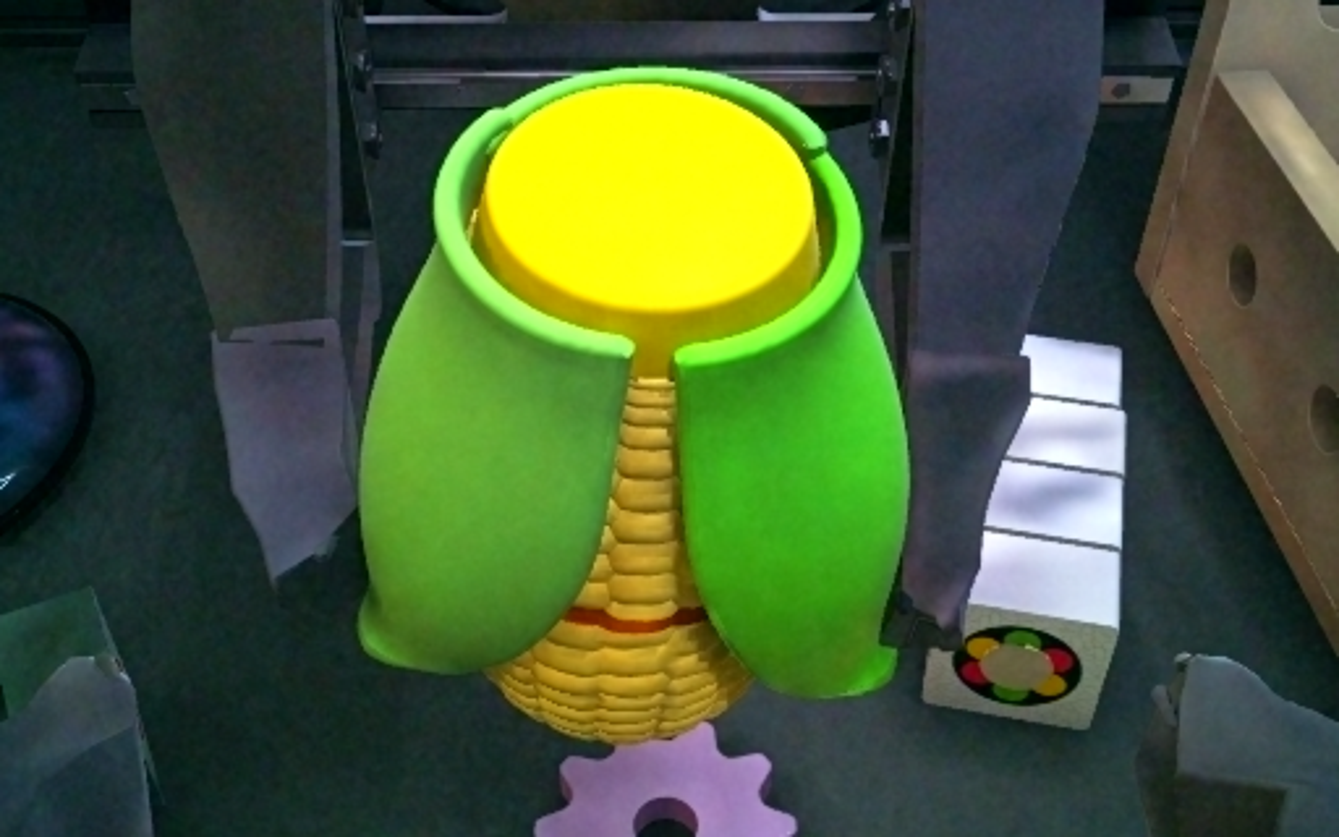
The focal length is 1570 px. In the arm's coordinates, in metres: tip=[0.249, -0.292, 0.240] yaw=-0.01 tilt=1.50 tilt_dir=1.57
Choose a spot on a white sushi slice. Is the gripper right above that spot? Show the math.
White sushi slice: pixel (1052, 508)
Going straight down, the gripper lands: below the image
Offset right in the image ≈ 0.086 m
Offset up in the image ≈ 0.177 m
Image right, in the arm's axes = (cos(yaw), sin(yaw)) = (cos(-0.01), sin(-0.01)) = (1.000, -0.010)
Image up, in the arm's axes = (-sin(yaw), cos(yaw)) = (0.010, 1.000)
Move = offset right × image right + offset up × image up = 0.086 × (1.000, -0.010) + 0.177 × (0.010, 1.000) = (0.088, 0.176) m
Target = tip + move = (0.249, -0.292) + (0.088, 0.176) = (0.337, -0.116) m
Length of the move = √(0.088² + 0.176²) = 0.197 m
Lined up (within 0.02 m)? 0.197 ≥ 0.02, so no
